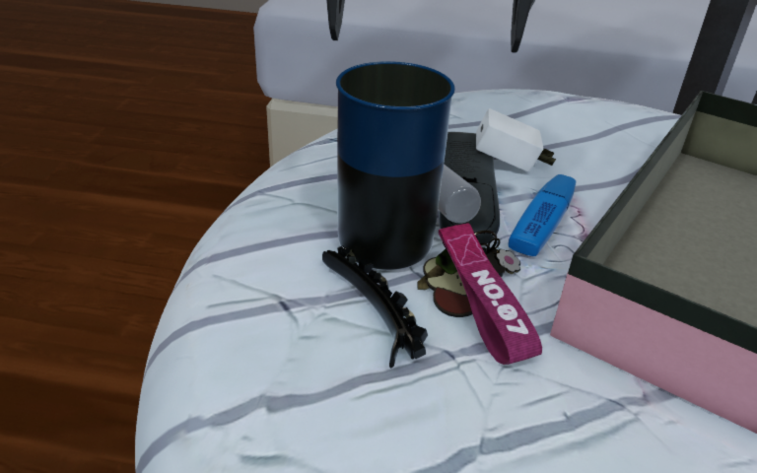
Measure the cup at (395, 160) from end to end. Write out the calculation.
True span ≈ 12.9 cm
Opposite edges: (395, 62), (395, 269)
Span in pixels = 269 - 62 = 207 px
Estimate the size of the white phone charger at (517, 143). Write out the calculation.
True span ≈ 6.7 cm
Opposite edges: (479, 127), (554, 160)
Span in pixels = √((554 - 479)² + (160 - 127)²) = 82 px
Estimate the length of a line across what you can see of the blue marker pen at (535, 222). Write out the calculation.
True span ≈ 2.5 cm
Opposite edges: (522, 214), (552, 233)
Span in pixels = √((552 - 522)² + (233 - 214)²) = 36 px
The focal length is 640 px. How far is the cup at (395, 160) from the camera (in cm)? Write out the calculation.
Depth = focal length × true span / span in pixels = 640 × 12.9 / 207 = 39.9 cm
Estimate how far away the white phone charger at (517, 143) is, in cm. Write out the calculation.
Depth = focal length × true span / span in pixels = 640 × 6.7 / 82 = 52.3 cm
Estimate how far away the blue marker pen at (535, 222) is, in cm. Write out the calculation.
Depth = focal length × true span / span in pixels = 640 × 2.5 / 36 = 44.4 cm
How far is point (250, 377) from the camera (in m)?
0.328
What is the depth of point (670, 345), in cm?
32.4
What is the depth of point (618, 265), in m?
0.422
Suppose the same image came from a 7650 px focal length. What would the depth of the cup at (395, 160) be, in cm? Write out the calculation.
Depth = focal length × true span / span in pixels = 7650 × 12.9 / 207 = 476.7 cm
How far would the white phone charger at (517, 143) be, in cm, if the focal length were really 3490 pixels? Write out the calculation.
Depth = focal length × true span / span in pixels = 3490 × 6.7 / 82 = 285.2 cm
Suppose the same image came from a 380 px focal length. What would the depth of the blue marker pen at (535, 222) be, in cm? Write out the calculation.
Depth = focal length × true span / span in pixels = 380 × 2.5 / 36 = 26.4 cm
